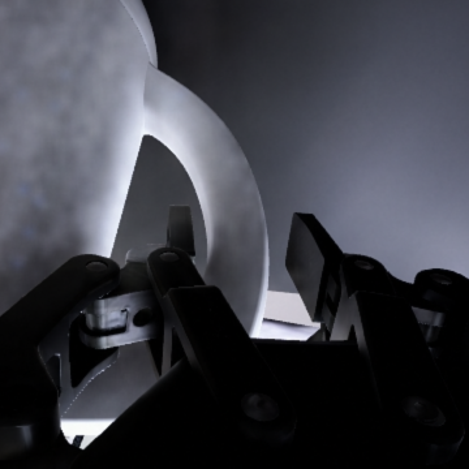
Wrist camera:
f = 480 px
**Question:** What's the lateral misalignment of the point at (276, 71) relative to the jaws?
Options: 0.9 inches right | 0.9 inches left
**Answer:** 0.9 inches right

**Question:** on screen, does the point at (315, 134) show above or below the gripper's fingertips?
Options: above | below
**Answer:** above

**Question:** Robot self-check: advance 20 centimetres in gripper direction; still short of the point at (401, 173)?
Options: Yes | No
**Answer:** No

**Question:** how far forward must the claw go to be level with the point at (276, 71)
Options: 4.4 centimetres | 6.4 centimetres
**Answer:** 6.4 centimetres

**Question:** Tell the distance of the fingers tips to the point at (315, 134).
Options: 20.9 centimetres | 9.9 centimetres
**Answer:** 9.9 centimetres

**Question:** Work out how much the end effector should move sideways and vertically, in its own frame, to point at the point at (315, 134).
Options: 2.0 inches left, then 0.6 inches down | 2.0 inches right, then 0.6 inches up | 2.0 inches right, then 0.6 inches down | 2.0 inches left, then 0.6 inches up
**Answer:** 2.0 inches right, then 0.6 inches up

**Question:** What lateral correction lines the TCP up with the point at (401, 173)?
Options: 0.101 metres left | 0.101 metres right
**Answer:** 0.101 metres right

